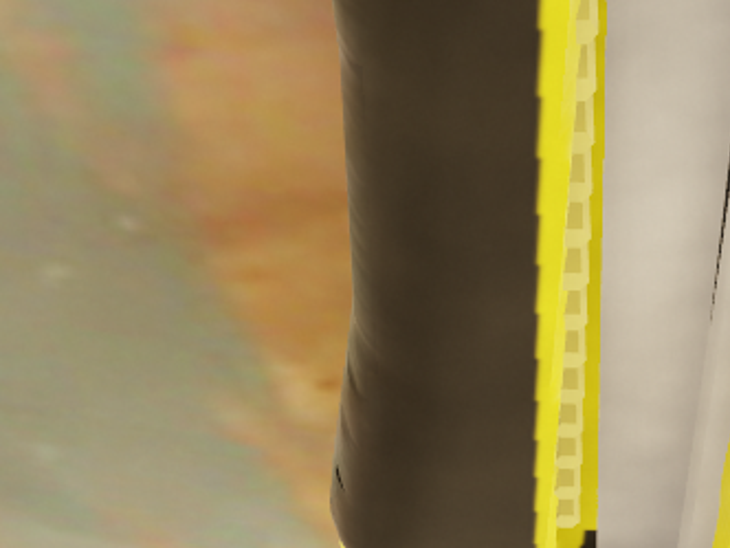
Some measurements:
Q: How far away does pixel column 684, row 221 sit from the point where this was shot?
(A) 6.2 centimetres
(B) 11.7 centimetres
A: B
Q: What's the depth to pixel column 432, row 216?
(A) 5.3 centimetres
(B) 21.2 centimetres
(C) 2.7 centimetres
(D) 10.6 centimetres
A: D
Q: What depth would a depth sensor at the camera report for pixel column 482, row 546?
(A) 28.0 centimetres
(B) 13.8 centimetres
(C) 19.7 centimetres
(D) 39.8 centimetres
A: B
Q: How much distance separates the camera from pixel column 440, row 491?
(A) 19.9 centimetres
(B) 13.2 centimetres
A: B
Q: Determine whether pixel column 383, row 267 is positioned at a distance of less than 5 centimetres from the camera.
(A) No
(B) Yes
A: A
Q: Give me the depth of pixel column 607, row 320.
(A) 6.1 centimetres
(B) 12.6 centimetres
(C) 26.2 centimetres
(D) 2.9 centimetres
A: B
